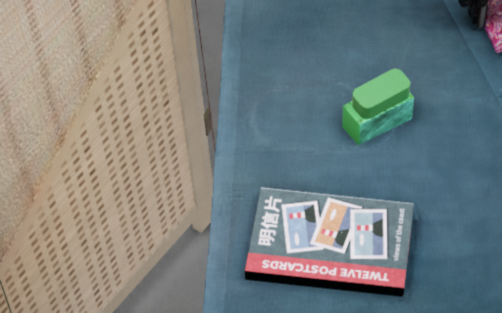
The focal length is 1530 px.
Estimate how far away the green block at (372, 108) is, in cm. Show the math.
True size ≈ 7.7 cm
Endpoints: (342, 123), (409, 90)
Apparent size = sqrt((409 - 342)^2 + (123 - 90)^2) = 75 px
Depth = focal length * true size / apparent size = 1530 * 7.7 / 75 = 157.1 cm
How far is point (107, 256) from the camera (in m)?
2.121
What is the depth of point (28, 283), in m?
1.964
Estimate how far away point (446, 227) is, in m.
1.471
